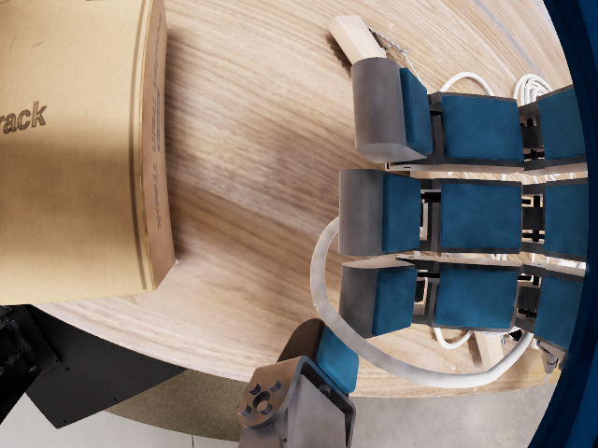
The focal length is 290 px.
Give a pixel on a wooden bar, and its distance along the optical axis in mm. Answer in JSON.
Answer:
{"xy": [356, 31], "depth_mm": 160}

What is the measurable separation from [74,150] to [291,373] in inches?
4.01

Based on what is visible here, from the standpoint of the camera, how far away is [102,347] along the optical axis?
1.786ft

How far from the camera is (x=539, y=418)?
45.3 centimetres

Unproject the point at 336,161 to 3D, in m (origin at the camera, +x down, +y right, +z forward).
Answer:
(-0.040, 0.025, 0.185)

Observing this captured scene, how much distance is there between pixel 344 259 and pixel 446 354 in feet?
0.519

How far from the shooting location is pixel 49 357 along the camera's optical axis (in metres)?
0.477

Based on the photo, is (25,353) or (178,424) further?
(178,424)

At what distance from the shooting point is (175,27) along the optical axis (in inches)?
5.64

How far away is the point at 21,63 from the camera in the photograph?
6.4 centimetres

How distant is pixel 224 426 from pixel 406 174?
130.5 centimetres

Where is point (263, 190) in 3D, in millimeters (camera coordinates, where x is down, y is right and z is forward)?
(-20, -21, 169)

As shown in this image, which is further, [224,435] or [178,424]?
[224,435]

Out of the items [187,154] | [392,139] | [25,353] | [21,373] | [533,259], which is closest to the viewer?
[392,139]

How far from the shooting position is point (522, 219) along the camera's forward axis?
0.087 metres

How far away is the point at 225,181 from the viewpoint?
0.530 feet

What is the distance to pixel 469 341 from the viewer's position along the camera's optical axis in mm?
248

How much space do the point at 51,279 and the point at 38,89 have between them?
7.2cm
